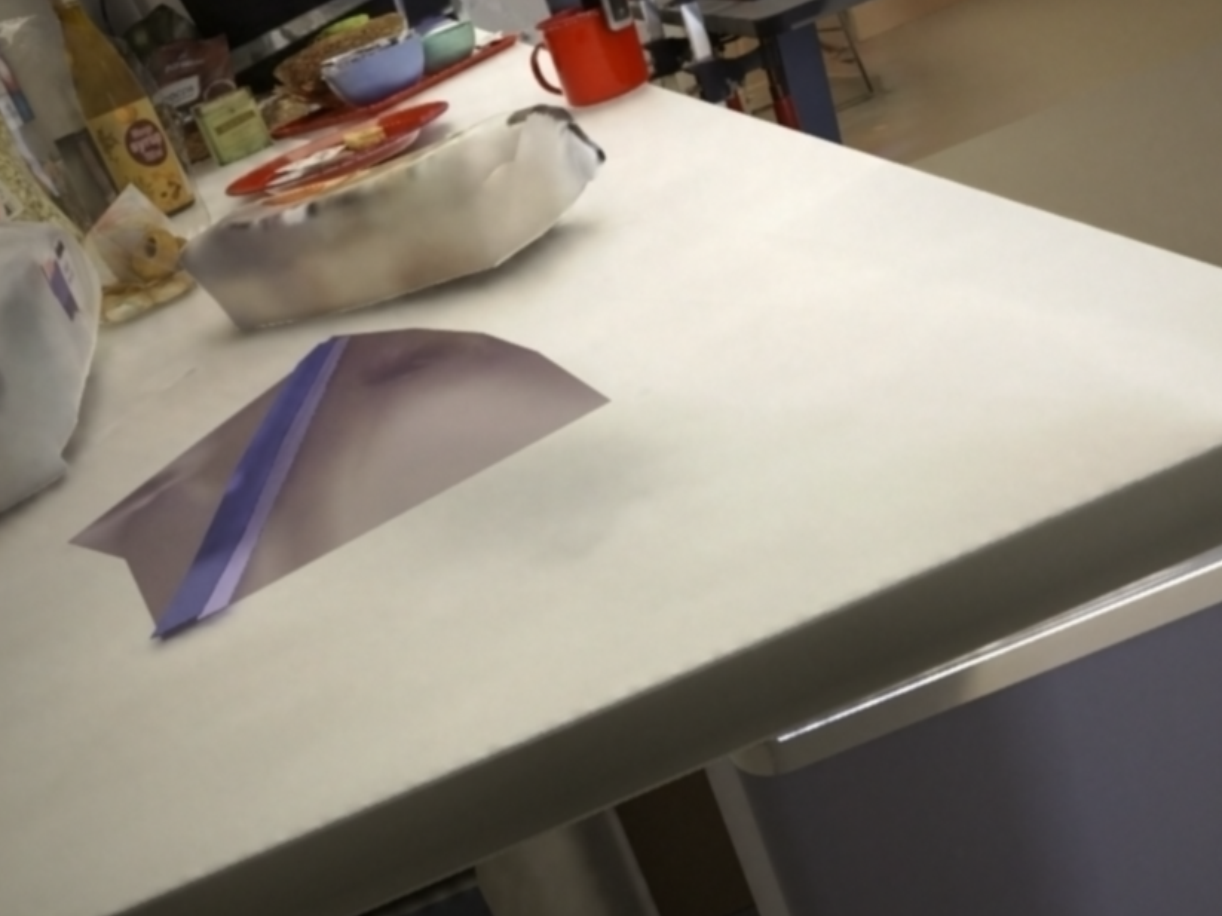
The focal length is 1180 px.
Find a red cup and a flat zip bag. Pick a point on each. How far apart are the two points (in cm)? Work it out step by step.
Red cup: at (603, 63), depth ≈ 104.0 cm
Flat zip bag: at (337, 420), depth ≈ 53.2 cm
Offset across the image ≈ 34.0 cm
Depth offset = 104.0 − 53.2 = 50.8 cm
Distance = √(offset across the image² + depth offset²) = √(34.0² + 50.8²) = 61.1 cm
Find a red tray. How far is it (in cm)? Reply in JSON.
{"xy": [309, 120], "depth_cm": 182.1}
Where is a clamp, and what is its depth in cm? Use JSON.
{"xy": [716, 72], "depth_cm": 119.6}
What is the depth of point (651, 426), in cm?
42.0
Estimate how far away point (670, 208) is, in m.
0.671
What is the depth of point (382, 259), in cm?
67.7
